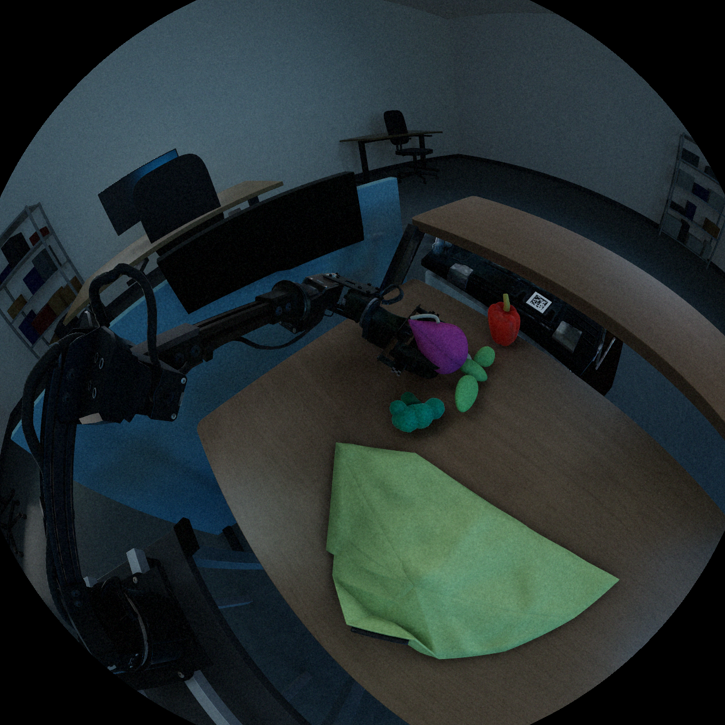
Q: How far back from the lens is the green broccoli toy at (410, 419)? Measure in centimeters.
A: 26.6 centimeters
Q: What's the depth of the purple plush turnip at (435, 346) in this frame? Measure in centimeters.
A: 27.2 centimeters
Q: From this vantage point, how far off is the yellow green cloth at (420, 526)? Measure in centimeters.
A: 20.5 centimeters
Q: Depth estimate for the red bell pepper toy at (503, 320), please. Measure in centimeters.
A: 31.0 centimeters
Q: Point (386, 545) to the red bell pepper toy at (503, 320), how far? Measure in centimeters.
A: 28.3 centimeters
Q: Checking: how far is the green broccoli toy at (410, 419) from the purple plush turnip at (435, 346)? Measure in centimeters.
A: 7.8 centimeters
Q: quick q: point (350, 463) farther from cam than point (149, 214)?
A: Nope
